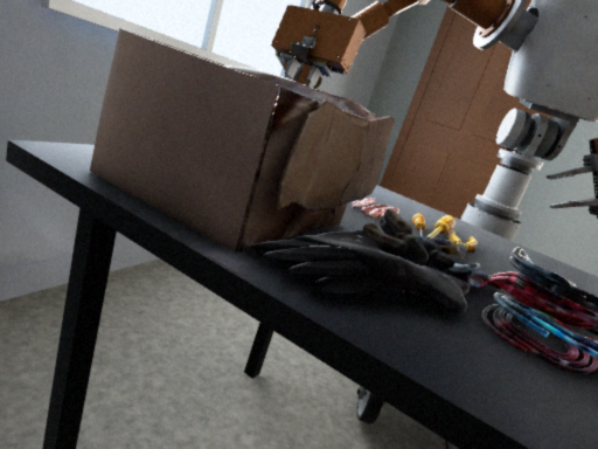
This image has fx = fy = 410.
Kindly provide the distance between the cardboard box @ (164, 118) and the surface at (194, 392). 102.3 centimetres
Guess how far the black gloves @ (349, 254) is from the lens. 43.9 centimetres
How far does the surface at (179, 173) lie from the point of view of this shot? 45.1 centimetres
